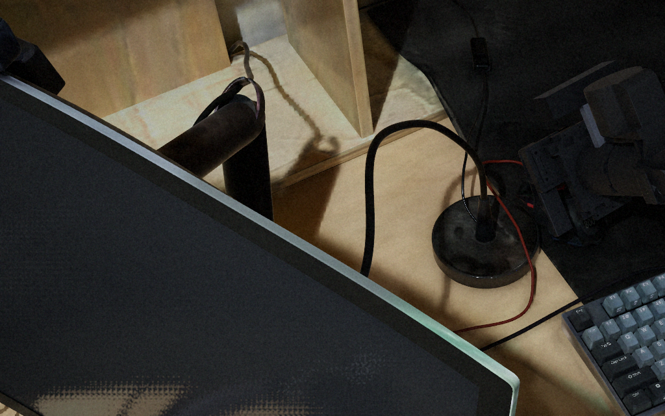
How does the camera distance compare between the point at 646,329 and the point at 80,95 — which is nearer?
the point at 646,329

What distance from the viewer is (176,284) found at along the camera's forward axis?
0.557 m

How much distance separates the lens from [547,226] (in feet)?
3.542

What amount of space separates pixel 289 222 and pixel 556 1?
496 mm

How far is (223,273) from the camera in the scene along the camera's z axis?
0.511m

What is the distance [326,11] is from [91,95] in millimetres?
345

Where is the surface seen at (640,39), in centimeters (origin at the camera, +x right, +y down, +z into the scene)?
(40.3, -21.9, 129.4)

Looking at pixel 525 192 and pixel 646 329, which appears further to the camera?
pixel 525 192

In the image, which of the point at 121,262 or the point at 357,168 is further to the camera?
the point at 357,168

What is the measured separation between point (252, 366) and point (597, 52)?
2.881ft

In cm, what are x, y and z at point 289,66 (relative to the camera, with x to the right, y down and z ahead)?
(-5.7, -19.1, 133.8)

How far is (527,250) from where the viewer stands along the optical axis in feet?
3.551

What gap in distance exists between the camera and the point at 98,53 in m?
1.246

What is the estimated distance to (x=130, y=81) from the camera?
1.297m

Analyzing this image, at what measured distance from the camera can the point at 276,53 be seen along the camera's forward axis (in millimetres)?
1360

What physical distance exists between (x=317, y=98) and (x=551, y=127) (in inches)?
11.86

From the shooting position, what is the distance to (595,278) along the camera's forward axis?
1072 mm
